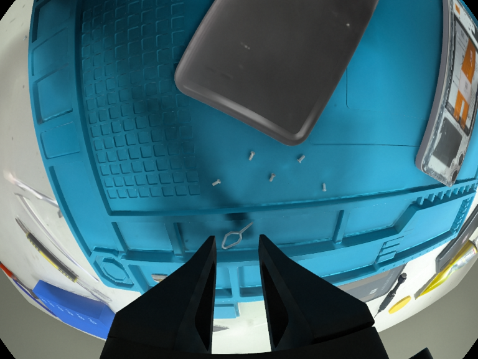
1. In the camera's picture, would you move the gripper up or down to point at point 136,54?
Up
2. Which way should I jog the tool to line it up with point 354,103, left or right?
Right
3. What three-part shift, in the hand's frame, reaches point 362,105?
69mm to the right, 81mm up, 8mm forward
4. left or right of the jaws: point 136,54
Left
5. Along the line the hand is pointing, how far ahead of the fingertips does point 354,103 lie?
8mm
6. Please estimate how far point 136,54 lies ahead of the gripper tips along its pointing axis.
8mm
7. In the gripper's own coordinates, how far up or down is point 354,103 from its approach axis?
82mm up
